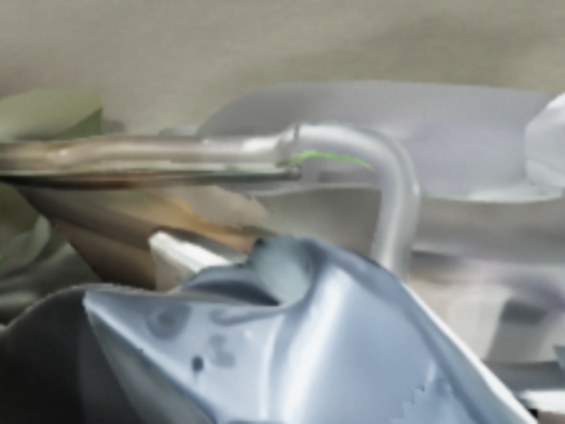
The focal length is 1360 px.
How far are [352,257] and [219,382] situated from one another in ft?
0.263

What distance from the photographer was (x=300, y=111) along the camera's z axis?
40.81 inches

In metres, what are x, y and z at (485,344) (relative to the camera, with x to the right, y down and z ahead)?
(0.139, 0.092, 0.948)

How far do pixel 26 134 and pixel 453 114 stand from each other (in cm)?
44.3

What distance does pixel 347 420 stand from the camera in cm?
57.3

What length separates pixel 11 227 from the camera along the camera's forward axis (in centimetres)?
112.2

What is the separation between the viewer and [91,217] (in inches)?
39.66

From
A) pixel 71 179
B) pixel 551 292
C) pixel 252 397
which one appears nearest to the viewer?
pixel 252 397

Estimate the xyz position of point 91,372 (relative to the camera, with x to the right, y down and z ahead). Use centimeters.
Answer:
(-9.5, 8.1, 67.2)

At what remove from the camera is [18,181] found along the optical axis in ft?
3.131

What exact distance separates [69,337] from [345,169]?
14.07 inches

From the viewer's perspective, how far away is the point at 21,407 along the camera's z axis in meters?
0.695

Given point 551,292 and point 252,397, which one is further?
point 551,292

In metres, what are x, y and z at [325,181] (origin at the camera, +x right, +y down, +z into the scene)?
(0.030, -0.021, 0.985)

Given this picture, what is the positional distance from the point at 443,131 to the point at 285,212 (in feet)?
0.648

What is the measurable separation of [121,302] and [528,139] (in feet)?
0.895

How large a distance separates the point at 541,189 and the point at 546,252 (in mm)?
162

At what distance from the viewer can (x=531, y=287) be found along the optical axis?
40.55 inches

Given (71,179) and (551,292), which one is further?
(551,292)

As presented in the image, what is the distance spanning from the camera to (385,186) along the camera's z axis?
0.798 metres

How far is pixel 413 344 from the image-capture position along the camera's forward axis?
566 millimetres

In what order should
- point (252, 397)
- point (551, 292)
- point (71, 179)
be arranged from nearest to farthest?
point (252, 397), point (71, 179), point (551, 292)
